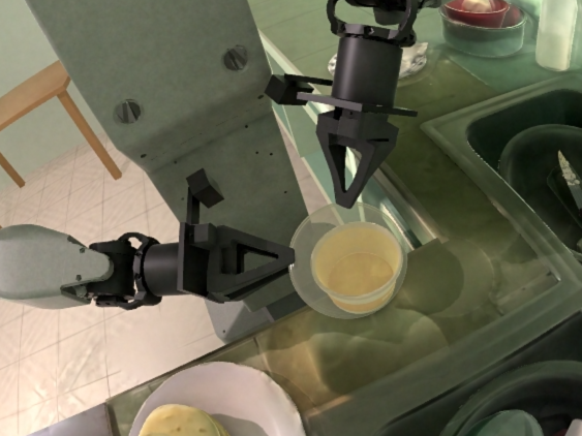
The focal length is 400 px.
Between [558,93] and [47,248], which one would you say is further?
[558,93]

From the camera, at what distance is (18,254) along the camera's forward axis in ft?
1.249

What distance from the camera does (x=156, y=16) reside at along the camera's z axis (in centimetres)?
31.7

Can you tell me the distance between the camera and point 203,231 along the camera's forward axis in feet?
1.207

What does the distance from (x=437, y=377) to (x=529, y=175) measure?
1.634ft

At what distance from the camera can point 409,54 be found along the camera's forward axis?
78.2 centimetres

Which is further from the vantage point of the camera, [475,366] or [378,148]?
[475,366]

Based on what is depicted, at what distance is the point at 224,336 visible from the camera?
108.5 centimetres

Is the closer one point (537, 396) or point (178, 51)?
point (178, 51)

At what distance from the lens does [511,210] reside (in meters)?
0.495

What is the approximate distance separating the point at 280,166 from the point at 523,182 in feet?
1.554

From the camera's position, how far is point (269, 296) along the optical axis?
0.748m

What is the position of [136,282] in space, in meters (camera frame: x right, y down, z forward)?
(-0.161, 0.066, 0.390)

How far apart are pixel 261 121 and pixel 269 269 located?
0.216 m

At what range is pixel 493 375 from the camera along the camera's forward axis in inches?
15.59

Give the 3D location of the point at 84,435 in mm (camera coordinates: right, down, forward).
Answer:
(-278, 284, 423)

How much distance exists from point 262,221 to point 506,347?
0.394 metres

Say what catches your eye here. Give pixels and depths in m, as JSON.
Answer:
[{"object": "white plastic bottle", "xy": [564, 0], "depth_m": 0.573}, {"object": "clear tub lid", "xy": [355, 256], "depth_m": 0.372}]
